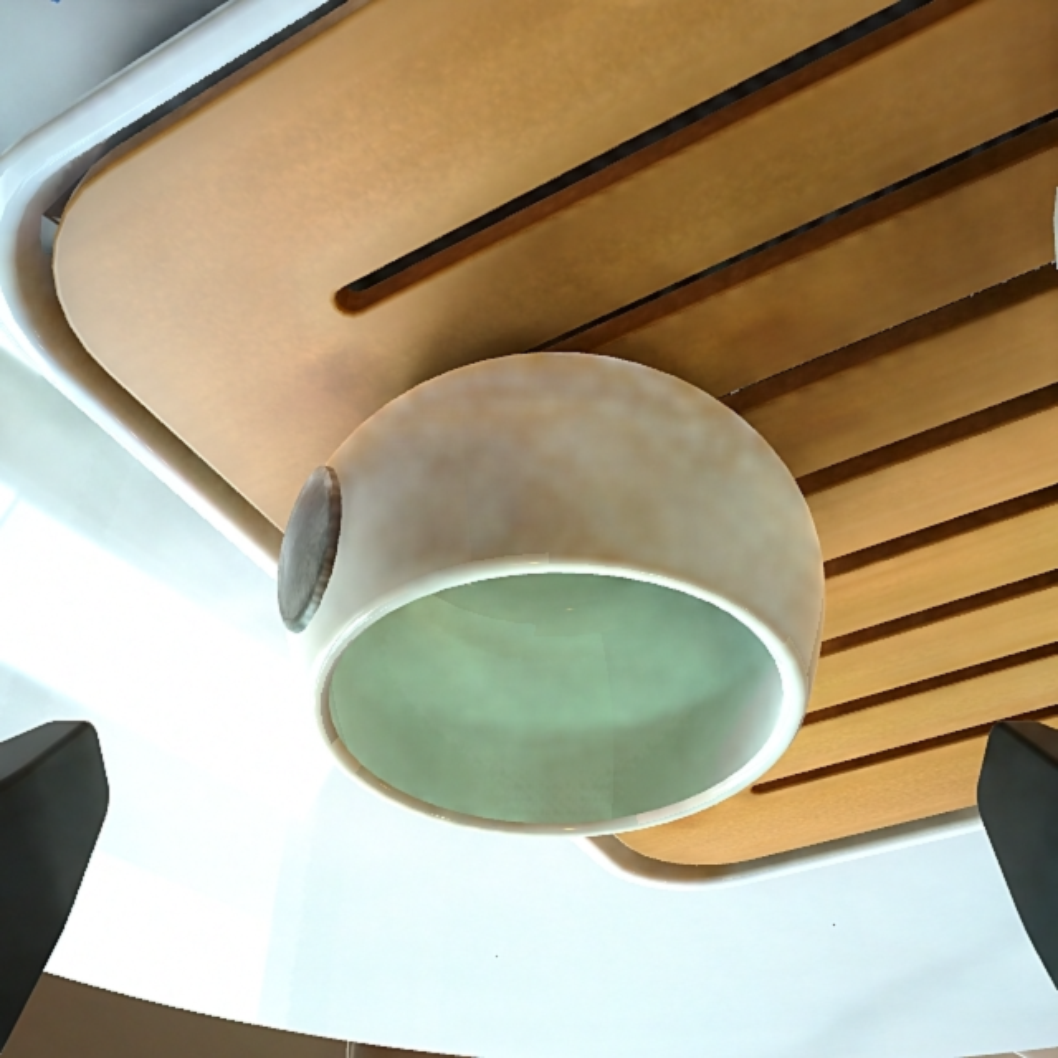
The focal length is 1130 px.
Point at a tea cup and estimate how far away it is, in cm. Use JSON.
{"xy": [437, 594], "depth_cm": 16.5}
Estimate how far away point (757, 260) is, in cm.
13.5
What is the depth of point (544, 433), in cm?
11.5
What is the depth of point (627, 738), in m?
0.161
